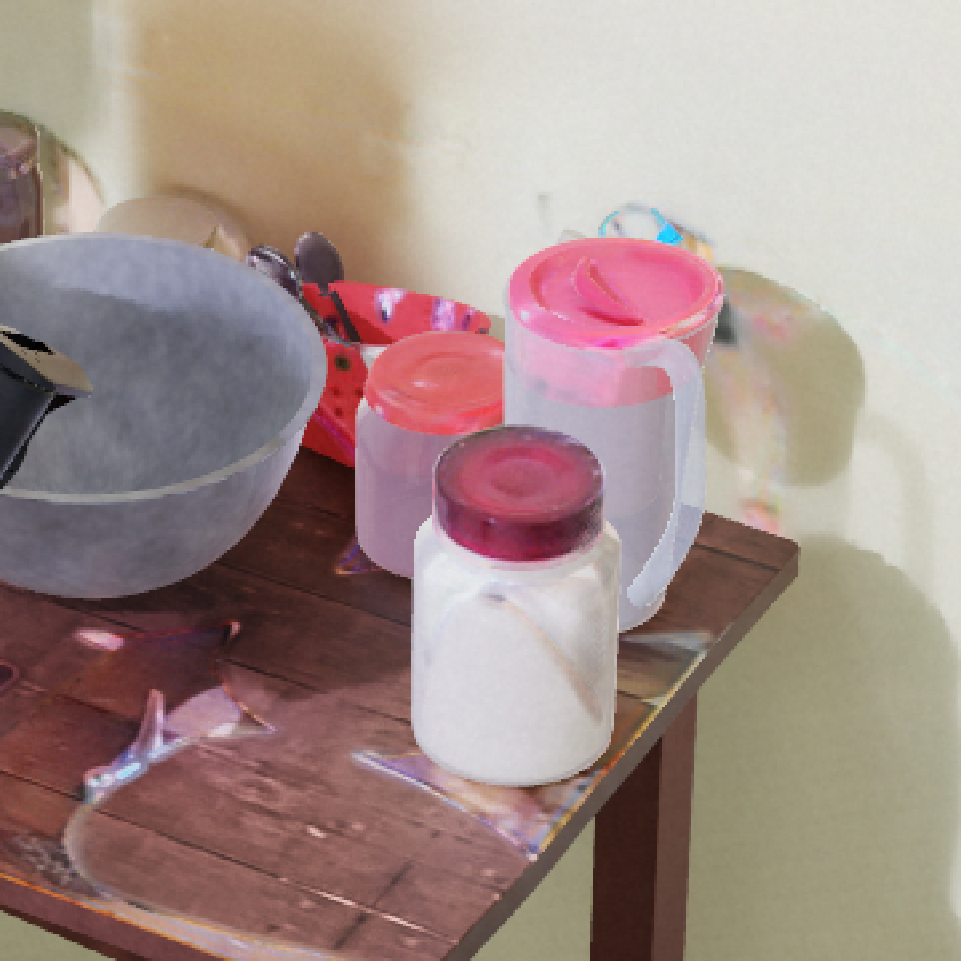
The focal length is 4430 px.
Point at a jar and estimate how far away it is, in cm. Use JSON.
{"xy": [492, 716], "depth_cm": 269.4}
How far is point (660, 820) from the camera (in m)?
3.025
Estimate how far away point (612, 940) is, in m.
3.104
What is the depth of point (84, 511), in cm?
277.2
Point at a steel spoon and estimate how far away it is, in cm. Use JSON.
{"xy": [321, 268], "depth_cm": 302.7}
